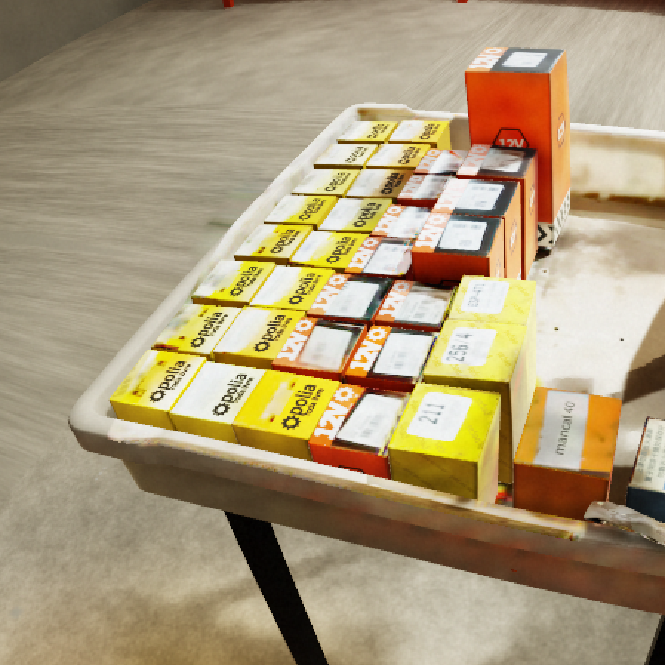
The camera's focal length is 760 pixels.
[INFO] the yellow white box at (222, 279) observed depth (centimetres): 62.1
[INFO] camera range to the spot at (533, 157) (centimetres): 65.6
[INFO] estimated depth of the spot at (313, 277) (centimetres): 60.6
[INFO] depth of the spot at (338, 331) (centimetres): 54.5
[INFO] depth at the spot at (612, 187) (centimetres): 79.0
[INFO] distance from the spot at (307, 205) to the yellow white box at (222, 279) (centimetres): 12.4
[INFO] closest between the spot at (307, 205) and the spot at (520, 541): spot at (520, 541)
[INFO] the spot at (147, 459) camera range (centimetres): 51.0
